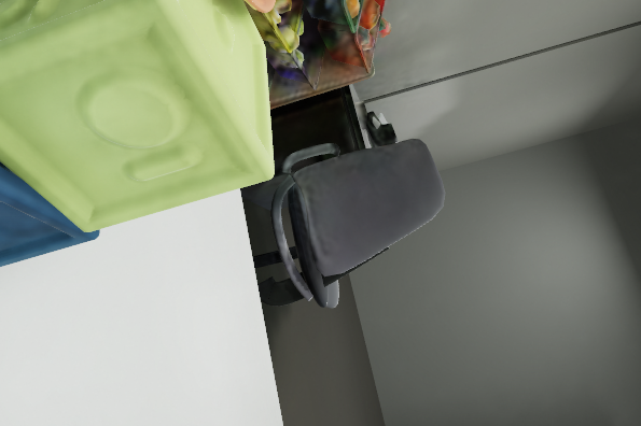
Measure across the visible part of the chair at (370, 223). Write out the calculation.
Physical span: about 51.0 cm
Edge pixels: (272, 228), (430, 220)
Apparent span = sqrt((430 - 272)^2 + (228 - 220)^2) = 158 px
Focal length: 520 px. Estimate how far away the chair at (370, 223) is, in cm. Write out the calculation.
Distance from the camera = focal length * physical span / apparent span = 520 * 51.0 / 158 = 167.8 cm
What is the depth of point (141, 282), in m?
0.248
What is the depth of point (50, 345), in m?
0.181
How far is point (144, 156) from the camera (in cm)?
11.6
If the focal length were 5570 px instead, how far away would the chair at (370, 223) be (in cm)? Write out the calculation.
Distance from the camera = focal length * physical span / apparent span = 5570 * 51.0 / 158 = 1797.9 cm
